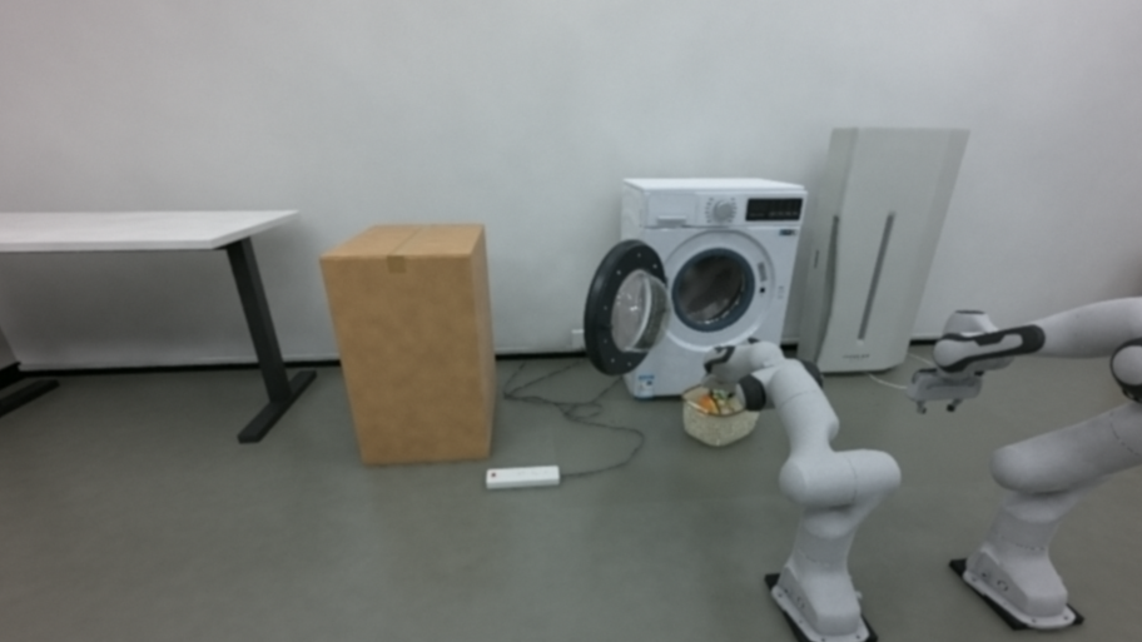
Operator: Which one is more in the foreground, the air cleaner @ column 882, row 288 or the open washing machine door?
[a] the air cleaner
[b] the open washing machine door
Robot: b
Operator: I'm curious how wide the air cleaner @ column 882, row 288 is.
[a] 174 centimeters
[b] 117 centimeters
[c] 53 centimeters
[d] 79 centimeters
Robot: c
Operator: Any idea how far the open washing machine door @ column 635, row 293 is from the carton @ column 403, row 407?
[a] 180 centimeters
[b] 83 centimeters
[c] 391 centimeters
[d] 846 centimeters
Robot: b
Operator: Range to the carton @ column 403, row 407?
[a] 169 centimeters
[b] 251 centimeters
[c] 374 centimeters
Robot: a
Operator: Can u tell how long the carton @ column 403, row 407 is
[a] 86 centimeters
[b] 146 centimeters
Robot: a
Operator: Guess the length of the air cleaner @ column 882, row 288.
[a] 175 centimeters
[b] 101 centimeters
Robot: b
